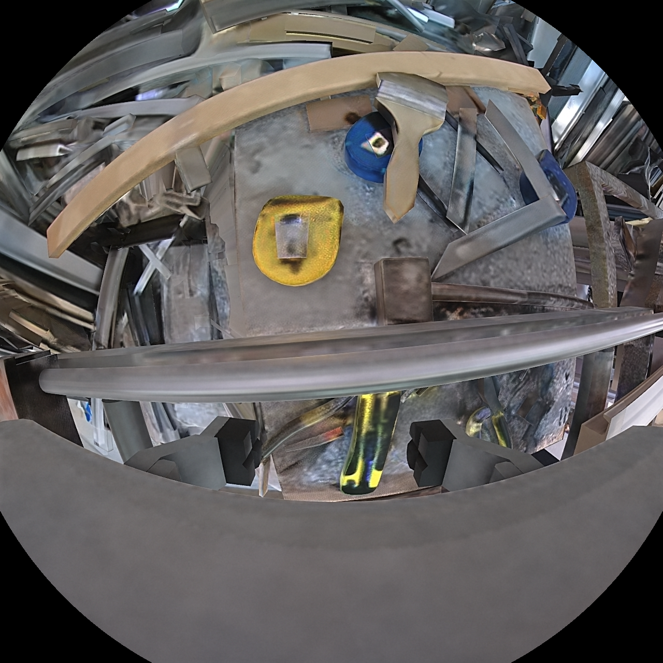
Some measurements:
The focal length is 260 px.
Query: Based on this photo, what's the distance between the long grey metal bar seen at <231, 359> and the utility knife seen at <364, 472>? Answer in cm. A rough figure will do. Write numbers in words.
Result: eighteen centimetres
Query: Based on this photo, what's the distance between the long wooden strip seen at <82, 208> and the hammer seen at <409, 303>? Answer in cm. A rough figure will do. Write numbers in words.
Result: thirty-eight centimetres
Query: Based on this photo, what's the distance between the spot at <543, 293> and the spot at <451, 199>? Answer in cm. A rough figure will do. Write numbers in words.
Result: fourteen centimetres
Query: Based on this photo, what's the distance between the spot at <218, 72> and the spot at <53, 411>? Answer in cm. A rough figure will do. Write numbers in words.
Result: thirty-nine centimetres
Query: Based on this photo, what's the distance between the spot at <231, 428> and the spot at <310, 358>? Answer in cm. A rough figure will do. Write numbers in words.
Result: five centimetres
